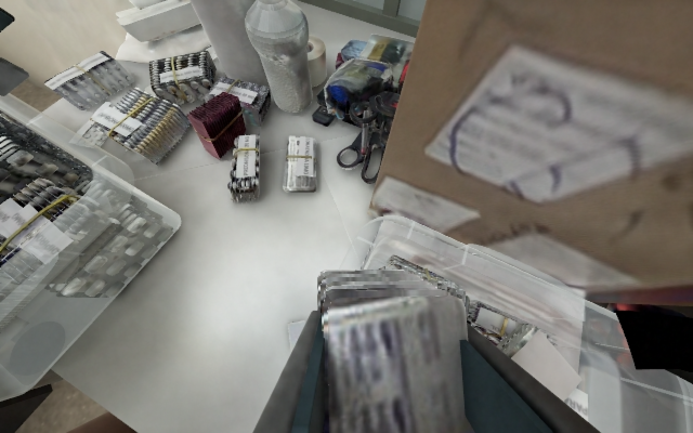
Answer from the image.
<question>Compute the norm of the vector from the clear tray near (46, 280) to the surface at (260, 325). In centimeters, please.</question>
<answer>Estimated: 17 centimeters.</answer>
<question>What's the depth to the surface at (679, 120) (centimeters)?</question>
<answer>Estimated at 8 centimeters.</answer>
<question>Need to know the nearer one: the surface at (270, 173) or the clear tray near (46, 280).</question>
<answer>The closer one is the clear tray near (46, 280).</answer>
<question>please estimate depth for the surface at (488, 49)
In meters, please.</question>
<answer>0.09 meters or so.</answer>
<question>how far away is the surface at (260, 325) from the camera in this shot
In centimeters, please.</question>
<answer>That's 24 centimeters.</answer>
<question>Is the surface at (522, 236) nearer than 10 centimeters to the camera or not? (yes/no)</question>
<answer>No.</answer>
